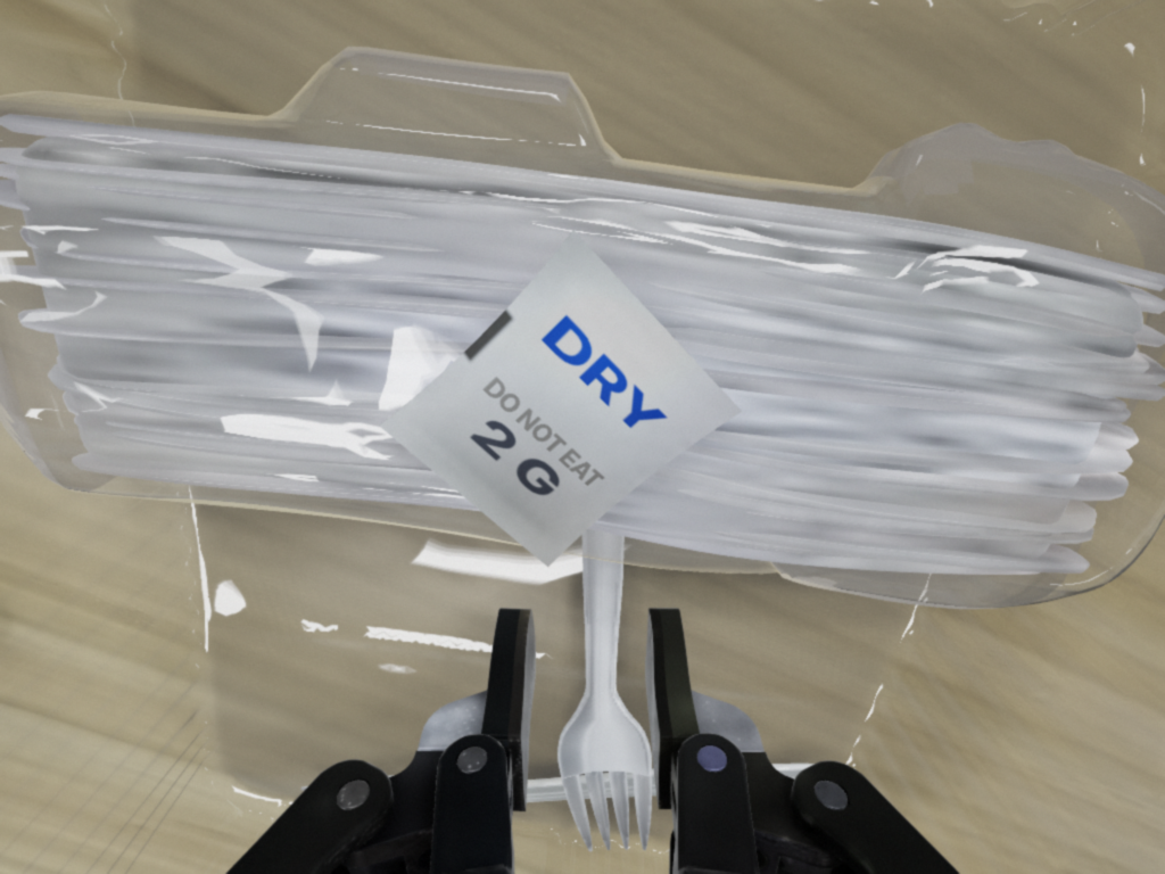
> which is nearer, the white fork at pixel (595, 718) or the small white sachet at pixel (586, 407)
Looks like the small white sachet.
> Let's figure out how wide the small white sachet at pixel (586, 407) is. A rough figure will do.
Just about 2in.
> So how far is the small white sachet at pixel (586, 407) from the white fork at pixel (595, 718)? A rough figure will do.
Around 5in, point to point.
